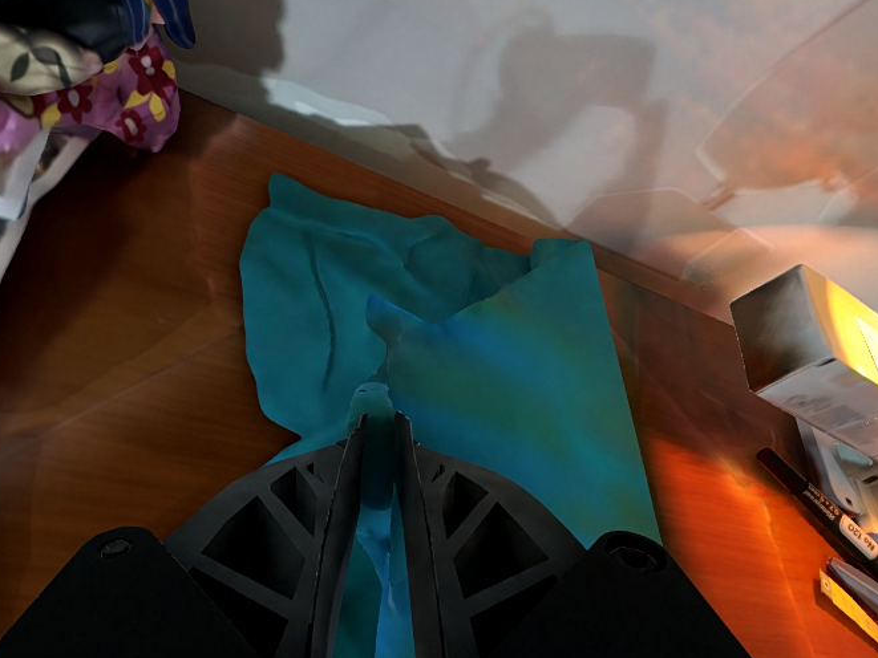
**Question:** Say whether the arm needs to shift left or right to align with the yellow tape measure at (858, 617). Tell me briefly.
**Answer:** The answer is right.

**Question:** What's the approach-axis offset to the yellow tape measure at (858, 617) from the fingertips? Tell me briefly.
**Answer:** 17.1 cm from the fingertips.

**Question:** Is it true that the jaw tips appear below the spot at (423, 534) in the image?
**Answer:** No.

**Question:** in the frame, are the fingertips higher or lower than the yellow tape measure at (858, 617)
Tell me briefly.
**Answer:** In the frame, the fingertips appear higher than the yellow tape measure at (858, 617).

